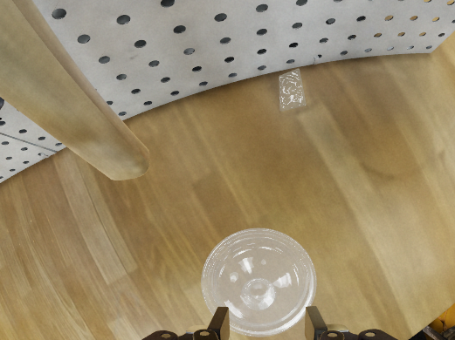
What's the image-vertical offset of the clear round lid at pixel (270,286) from the gripper's line in the wrist camera? Give it in mm.
up by 19
What's the image-vertical offset of the point at (196,157) from the gripper's line in the wrist camera? Give it in mm.
up by 118
What's the image-vertical offset of the point at (64,259) from the gripper's line in the wrist camera? Give it in mm.
up by 21
